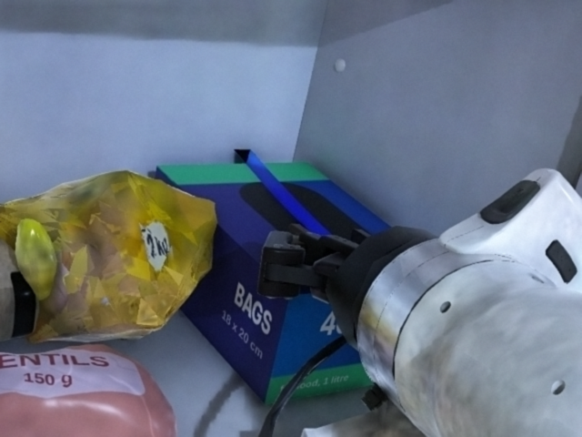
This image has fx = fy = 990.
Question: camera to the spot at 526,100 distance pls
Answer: about 62.0 centimetres

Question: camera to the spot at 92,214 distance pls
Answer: about 59.8 centimetres

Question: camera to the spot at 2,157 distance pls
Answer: about 68.7 centimetres

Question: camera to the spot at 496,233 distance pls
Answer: about 44.7 centimetres

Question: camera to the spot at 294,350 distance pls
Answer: about 61.5 centimetres

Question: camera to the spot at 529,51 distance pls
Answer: about 61.6 centimetres

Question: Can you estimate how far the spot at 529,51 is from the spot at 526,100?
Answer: about 3.0 centimetres

